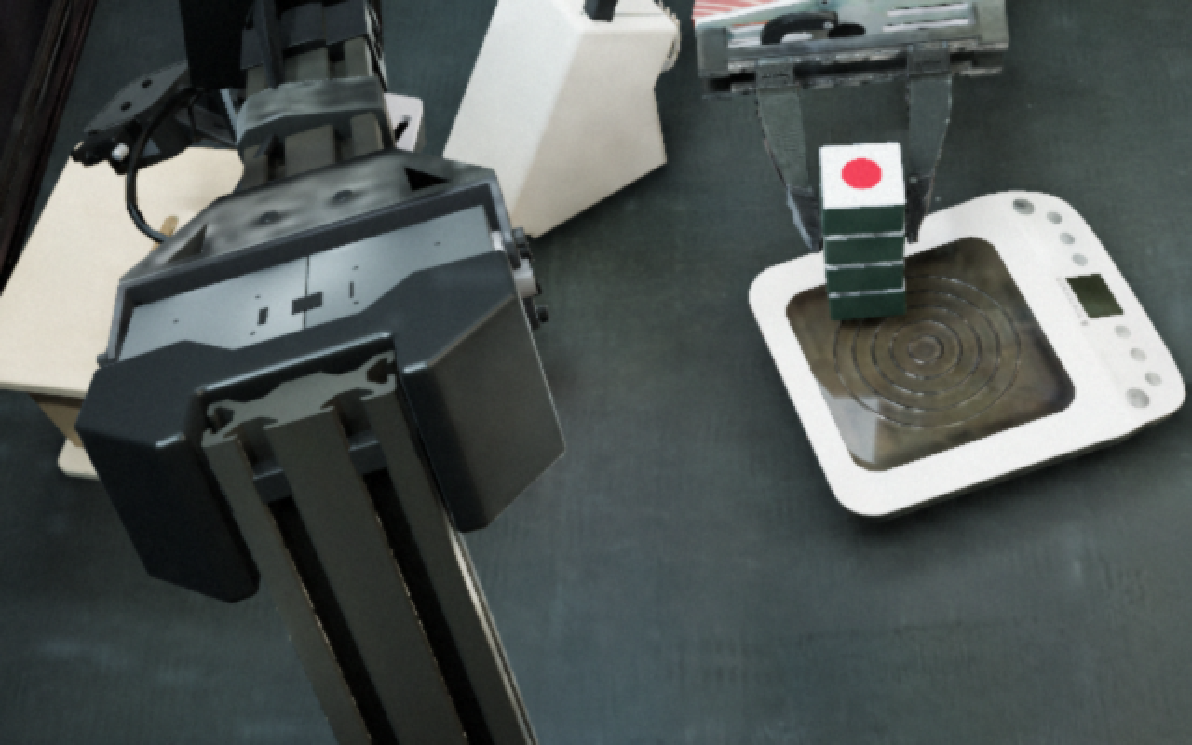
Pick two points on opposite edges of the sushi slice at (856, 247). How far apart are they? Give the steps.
True size: about 3.7 cm
Edge pixels: (825, 252), (904, 241)
Size in pixels = sqrt((904 - 825)^2 + (252 - 241)^2) = 80 px
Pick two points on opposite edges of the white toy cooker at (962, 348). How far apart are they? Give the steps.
True size: about 18.2 cm
Edge pixels: (793, 406), (1132, 292)
Size in pixels = sqrt((1132 - 793)^2 + (406 - 292)^2) = 358 px
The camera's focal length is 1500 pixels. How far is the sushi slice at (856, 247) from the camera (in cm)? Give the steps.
Depth = focal length * true size / size in pixels = 1500 * 3.7 / 80 = 69.4 cm
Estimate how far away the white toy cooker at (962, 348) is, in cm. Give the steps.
Depth = focal length * true size / size in pixels = 1500 * 18.2 / 358 = 76.3 cm
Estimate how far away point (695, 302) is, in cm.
82.0
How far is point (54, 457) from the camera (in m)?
0.828
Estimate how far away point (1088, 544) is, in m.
0.712
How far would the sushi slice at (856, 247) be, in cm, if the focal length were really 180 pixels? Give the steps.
Depth = focal length * true size / size in pixels = 180 * 3.7 / 80 = 8.3 cm
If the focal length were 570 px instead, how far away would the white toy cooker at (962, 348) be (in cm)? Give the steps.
Depth = focal length * true size / size in pixels = 570 * 18.2 / 358 = 29.0 cm
